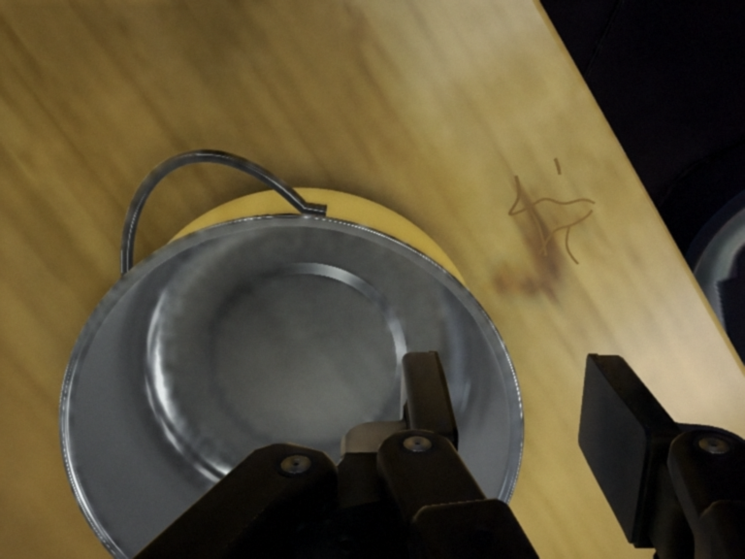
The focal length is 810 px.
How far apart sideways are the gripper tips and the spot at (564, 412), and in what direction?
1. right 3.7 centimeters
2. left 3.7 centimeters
1. right 3.7 centimeters
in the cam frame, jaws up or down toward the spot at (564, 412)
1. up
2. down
2. down
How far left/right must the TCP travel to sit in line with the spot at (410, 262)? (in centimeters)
left 1.5 centimeters
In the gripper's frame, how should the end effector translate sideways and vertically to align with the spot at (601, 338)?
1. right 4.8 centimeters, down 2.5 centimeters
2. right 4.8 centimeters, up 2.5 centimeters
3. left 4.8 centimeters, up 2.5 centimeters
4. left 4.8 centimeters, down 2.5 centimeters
1. right 4.8 centimeters, down 2.5 centimeters
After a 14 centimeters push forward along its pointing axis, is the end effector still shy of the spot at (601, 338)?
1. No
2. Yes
1. No
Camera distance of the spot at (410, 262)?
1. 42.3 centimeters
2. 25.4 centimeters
2. 25.4 centimeters
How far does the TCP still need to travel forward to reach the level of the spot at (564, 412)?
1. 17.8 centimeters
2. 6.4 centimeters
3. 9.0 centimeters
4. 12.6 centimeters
3. 9.0 centimeters
